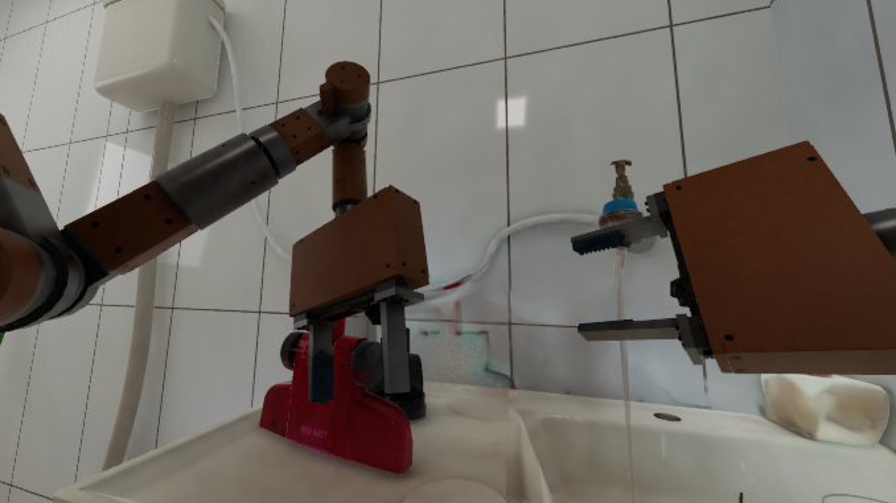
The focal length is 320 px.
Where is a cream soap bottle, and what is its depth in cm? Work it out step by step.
Location: (833, 399)
Edges: (818, 439), (827, 377)
Size in pixels = √((827 - 818)² + (439 - 377)²) = 63 px
Actual size ≈ 8.2 cm
Distance = focal length · actual size / size in pixels = 320 · 8.2 / 63 = 41.7 cm
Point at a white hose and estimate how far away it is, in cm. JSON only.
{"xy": [509, 230], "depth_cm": 63.3}
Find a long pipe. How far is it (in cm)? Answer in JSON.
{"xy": [134, 380], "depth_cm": 86.0}
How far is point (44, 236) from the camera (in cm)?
21.4
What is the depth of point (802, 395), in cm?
42.8
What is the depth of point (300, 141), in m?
0.32
